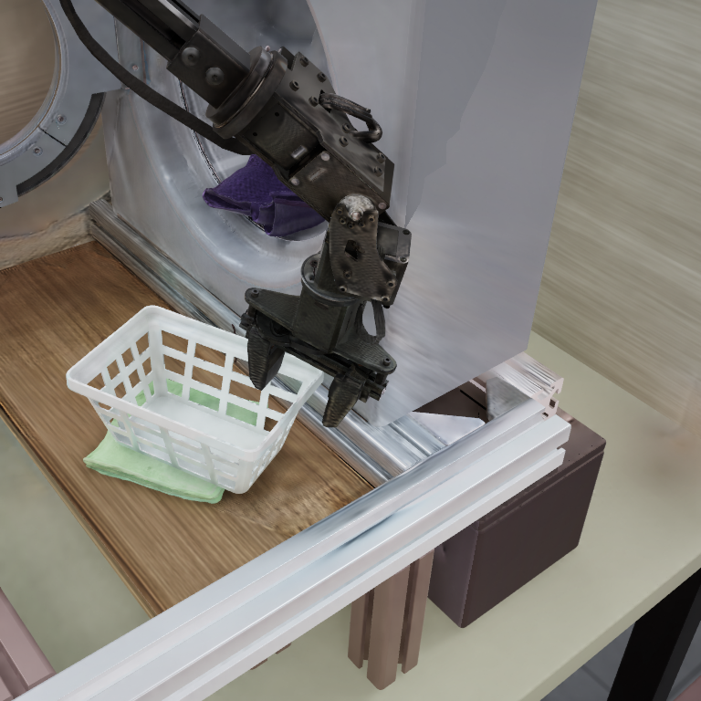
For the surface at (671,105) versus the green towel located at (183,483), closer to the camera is the green towel located at (183,483).
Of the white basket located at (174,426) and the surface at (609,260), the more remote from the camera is the surface at (609,260).
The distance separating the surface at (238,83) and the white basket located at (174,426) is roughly 0.24 meters.
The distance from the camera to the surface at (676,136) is 0.83 meters.
